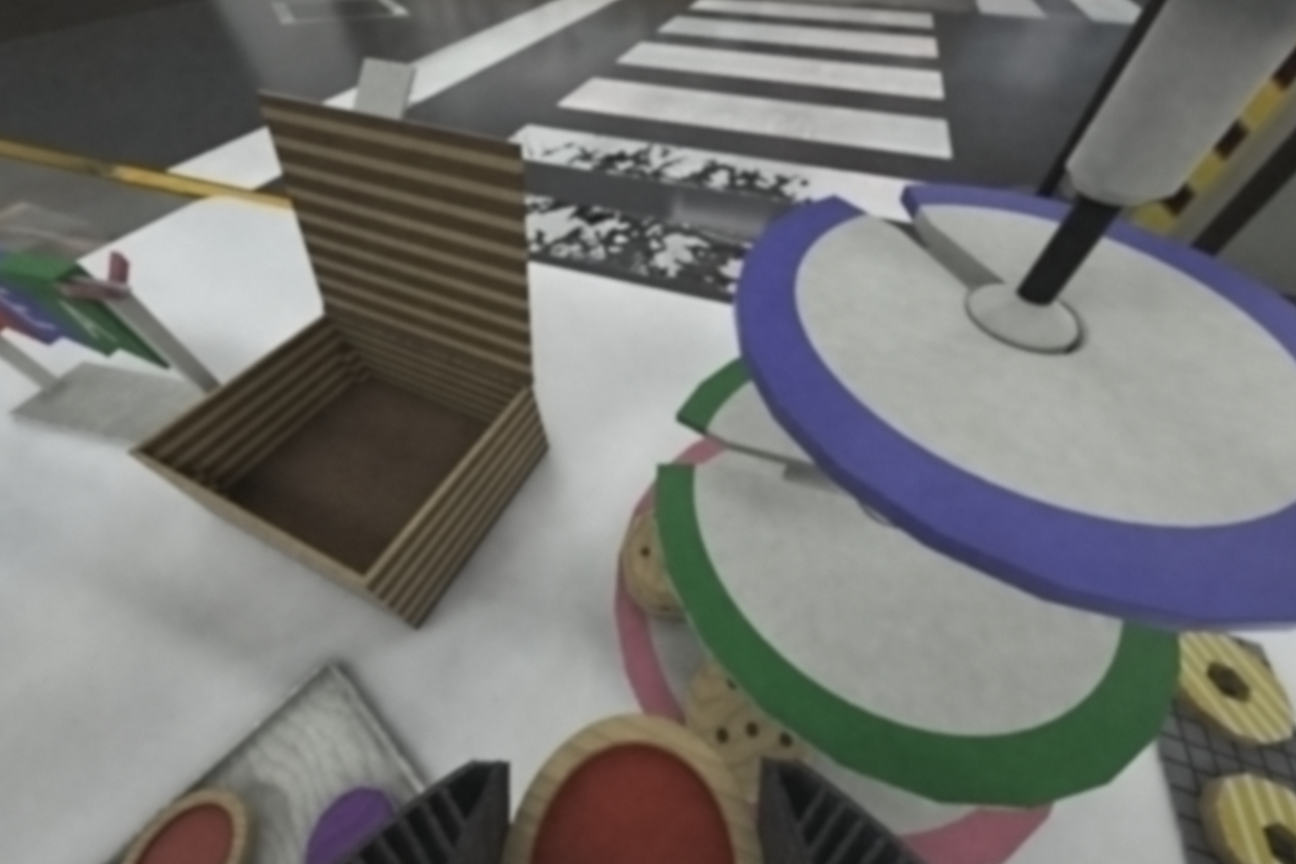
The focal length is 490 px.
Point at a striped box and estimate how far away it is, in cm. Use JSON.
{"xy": [404, 236], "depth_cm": 31.4}
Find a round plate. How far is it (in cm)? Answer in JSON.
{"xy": [1192, 365], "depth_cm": 10.8}
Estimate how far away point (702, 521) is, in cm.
18.0
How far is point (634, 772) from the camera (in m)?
0.11
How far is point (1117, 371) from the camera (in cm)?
10.7
